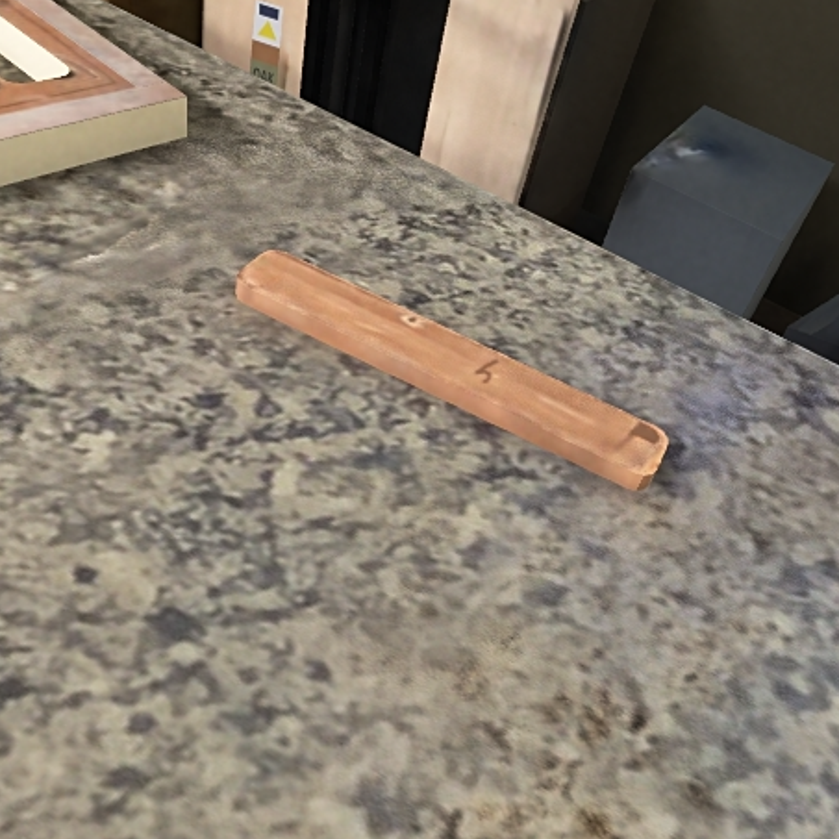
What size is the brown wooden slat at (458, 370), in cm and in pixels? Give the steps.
Physical span ≈ 12.5 cm
Edge pixels: (240, 268), (659, 465)
Span in pixels = sqrt((659 - 240)^2 + (465 - 268)^2) = 463 px
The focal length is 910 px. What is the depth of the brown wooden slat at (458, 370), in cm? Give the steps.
Distance from the camera = focal length * physical span / span in pixels = 910 * 12.5 / 463 = 24.6 cm
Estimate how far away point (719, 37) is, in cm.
190.5
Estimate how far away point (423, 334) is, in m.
0.248
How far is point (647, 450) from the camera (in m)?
0.236
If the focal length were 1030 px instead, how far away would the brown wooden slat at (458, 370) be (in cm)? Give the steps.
Distance from the camera = focal length * physical span / span in pixels = 1030 * 12.5 / 463 = 27.8 cm
